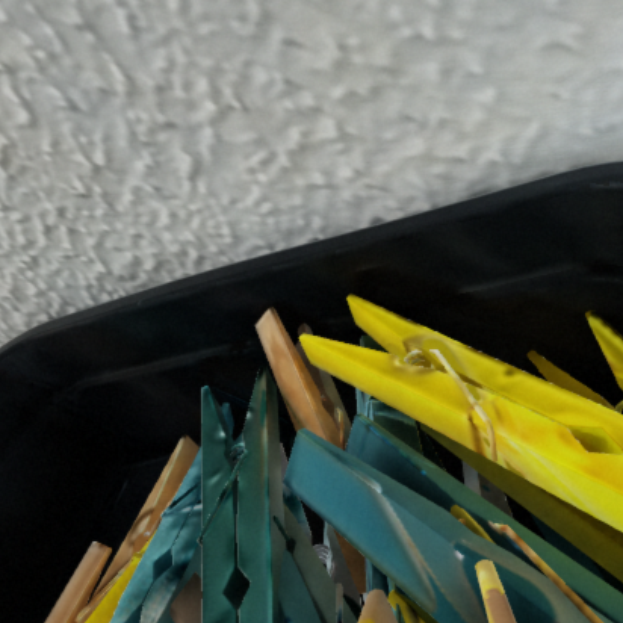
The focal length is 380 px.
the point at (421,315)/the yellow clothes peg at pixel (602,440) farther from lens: the point at (421,315)
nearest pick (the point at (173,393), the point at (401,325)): the point at (401,325)
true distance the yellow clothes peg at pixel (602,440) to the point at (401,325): 4 centimetres
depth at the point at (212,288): 12 centimetres
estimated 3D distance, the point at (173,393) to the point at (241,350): 4 centimetres
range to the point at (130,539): 12 centimetres
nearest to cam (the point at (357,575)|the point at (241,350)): the point at (357,575)
